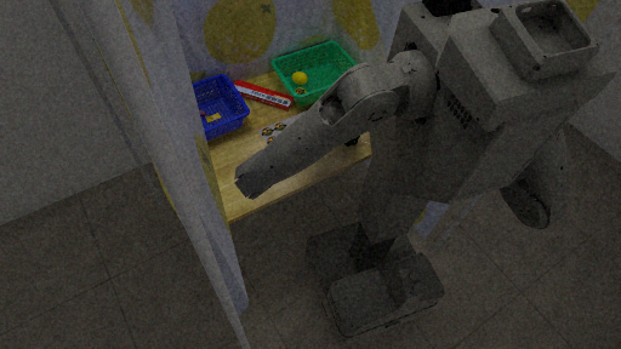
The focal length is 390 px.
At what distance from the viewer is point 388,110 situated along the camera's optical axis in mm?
844

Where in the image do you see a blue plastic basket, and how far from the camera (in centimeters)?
[227,108], 168.4 centimeters

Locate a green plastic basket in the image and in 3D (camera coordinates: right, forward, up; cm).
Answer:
[317,75], at (3.2, 183.3, 46.9)

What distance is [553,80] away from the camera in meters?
0.653

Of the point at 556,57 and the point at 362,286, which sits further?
the point at 362,286

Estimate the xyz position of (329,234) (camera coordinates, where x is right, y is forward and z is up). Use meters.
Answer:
(0.094, 1.924, -0.299)

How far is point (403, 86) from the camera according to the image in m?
0.821

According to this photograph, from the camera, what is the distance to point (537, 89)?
641 millimetres

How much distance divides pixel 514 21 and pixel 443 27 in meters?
0.206

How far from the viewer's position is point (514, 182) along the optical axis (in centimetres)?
111.5

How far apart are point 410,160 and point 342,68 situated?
3.075ft

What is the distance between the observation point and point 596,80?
2.203 ft

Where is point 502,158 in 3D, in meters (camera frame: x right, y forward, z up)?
(0.394, 0.792, 0.034)

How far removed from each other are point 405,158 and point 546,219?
1.403ft

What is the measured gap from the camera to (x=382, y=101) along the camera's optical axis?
0.807 metres

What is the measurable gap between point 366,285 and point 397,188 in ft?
2.062

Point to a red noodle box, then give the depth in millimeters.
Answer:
[263, 98], 1692 millimeters

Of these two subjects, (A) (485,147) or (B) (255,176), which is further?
(B) (255,176)

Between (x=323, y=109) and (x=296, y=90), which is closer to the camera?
(x=323, y=109)

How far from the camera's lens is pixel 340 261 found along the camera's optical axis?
1.849m
